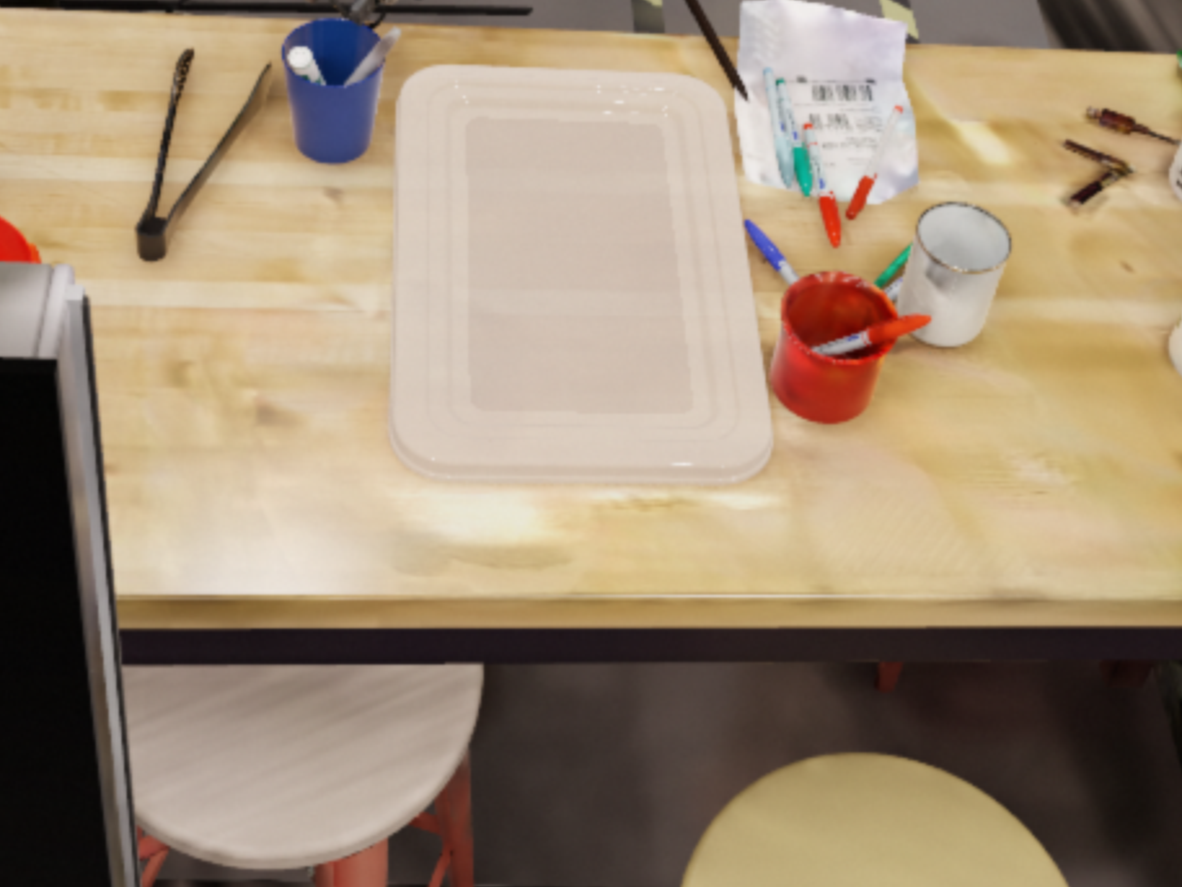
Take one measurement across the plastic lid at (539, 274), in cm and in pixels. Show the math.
Actual size ≈ 27.6 cm
Edges: (393, 273), (749, 277)
Size in the image = sqrt((749 - 393)^2 + (277 - 273)^2) = 356 px
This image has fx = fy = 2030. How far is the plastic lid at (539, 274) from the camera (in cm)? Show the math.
Distance from the camera = focal length * actual size / size in the image = 2030 * 27.6 / 356 = 157.4 cm
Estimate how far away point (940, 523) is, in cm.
146.4
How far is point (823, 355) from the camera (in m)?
1.511
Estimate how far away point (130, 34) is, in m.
1.727
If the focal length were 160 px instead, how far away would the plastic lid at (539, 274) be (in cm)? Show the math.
Distance from the camera = focal length * actual size / size in the image = 160 * 27.6 / 356 = 12.4 cm
